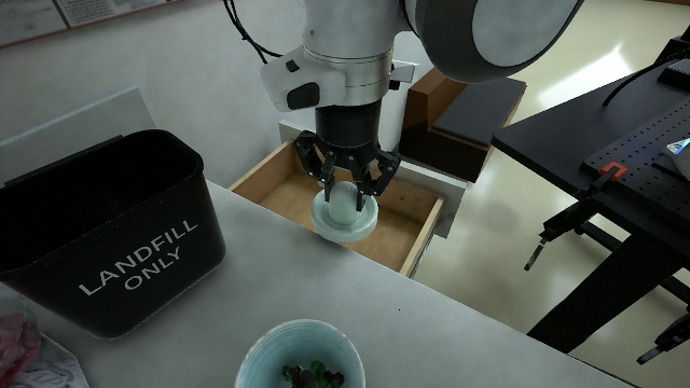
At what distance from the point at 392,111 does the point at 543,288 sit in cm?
105.2

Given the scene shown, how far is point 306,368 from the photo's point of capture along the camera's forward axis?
0.315 metres

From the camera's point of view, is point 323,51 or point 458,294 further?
point 458,294

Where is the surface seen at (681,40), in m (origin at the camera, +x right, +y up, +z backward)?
(0.964, 0.440, -0.916)

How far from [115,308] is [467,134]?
5.464 feet

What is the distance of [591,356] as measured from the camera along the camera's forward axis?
118.3 cm

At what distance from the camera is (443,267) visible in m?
1.444

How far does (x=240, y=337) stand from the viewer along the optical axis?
36.9 cm

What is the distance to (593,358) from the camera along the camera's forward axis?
1178 mm

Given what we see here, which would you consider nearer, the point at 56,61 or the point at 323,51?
the point at 323,51

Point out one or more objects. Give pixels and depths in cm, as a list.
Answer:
- black bin [105,207]: 38.1 cm

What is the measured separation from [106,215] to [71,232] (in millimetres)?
37

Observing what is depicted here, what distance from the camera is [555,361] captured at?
35.6 centimetres

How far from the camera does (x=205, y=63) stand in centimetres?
57.8

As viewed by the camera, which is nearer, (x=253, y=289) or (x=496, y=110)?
(x=253, y=289)

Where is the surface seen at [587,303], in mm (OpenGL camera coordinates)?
(520, -235, -688)

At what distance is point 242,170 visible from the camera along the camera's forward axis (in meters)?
0.773
